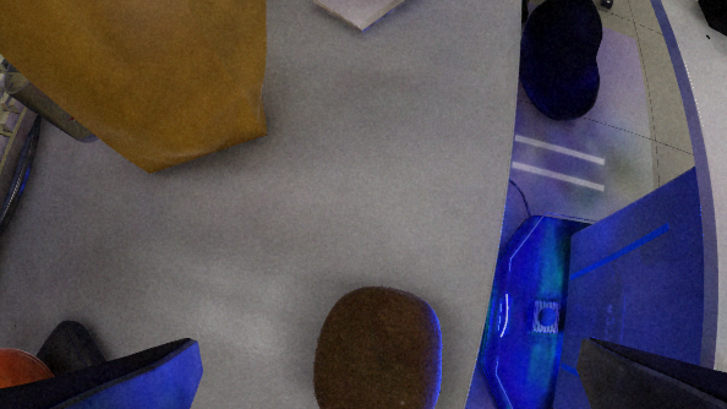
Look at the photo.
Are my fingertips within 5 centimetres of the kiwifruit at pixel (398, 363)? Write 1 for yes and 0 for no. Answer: 0
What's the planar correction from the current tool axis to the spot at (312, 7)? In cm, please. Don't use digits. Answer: Six centimetres to the left; sixteen centimetres up.
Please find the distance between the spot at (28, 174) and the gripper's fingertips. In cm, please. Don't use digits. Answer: Thirty-seven centimetres.
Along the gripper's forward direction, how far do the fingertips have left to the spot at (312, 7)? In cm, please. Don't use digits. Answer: Twenty-one centimetres.
